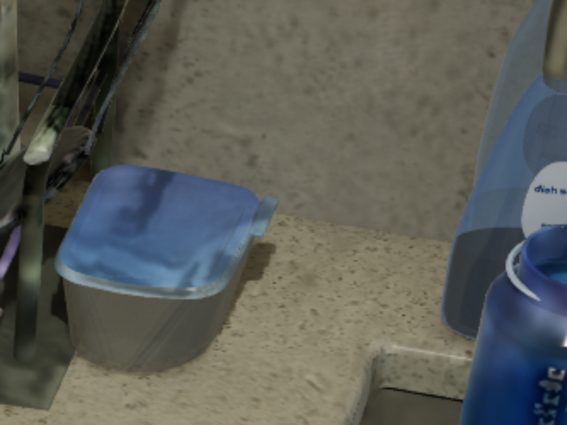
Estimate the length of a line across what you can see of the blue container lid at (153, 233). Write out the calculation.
Physical size: about 10.1 cm
Endpoints: (73, 217), (243, 251)
Size in the image = sqrt((243 - 73)^2 + (251 - 217)^2) = 173 px
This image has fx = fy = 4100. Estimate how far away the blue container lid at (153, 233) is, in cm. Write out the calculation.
Distance = focal length * physical size / size in the image = 4100 * 10.1 / 173 = 239.4 cm
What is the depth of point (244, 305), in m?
2.434
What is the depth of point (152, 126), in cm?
250.3
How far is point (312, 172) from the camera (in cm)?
249.4
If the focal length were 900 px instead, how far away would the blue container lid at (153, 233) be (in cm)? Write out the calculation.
Distance = focal length * physical size / size in the image = 900 * 10.1 / 173 = 52.5 cm
